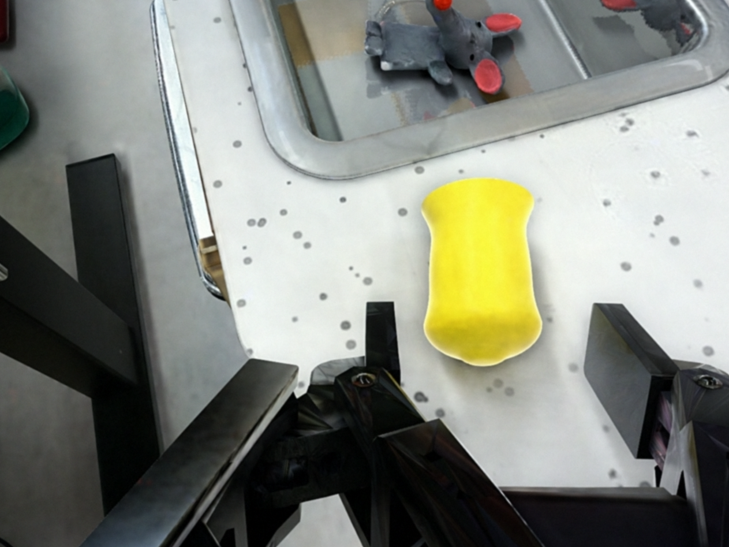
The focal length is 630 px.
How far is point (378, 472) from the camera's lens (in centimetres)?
10.0

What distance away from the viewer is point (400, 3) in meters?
0.347

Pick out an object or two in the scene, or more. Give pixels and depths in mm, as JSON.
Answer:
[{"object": "gray plush mouse", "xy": [412, 51], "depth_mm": 315}]

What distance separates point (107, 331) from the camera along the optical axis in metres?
0.679

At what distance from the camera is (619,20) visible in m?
0.287

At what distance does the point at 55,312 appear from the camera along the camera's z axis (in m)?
0.561

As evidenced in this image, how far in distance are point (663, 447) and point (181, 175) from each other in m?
0.317

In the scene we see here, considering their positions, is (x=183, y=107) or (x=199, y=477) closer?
(x=199, y=477)

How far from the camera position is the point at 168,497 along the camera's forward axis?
0.280 feet

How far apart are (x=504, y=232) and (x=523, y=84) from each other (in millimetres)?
172

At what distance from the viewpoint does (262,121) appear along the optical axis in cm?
22.9

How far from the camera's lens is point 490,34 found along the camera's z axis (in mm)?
310

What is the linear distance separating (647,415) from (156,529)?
100 mm

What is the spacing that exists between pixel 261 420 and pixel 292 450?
1.3 centimetres

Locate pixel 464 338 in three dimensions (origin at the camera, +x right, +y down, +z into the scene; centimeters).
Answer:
(2.7, 1.7, 16.7)

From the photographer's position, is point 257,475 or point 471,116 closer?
point 257,475

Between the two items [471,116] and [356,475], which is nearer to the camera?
[356,475]

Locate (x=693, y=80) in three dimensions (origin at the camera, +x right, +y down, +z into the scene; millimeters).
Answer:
(120, -71, 231)
